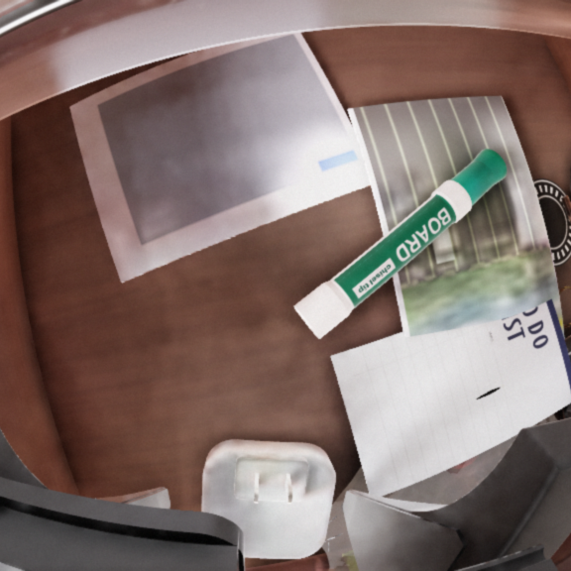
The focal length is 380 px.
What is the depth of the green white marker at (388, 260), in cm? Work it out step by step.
Real size ≈ 1.5 cm
Opposite edges: (375, 243), (397, 271)
Size in pixels = sqrt((397 - 375)^2 + (271 - 243)^2) = 36 px
Distance from the camera = focal length * real size / size in pixels = 380 * 1.5 / 36 = 15.8 cm
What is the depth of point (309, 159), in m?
0.167
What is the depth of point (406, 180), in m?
0.163
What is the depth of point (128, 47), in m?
0.062
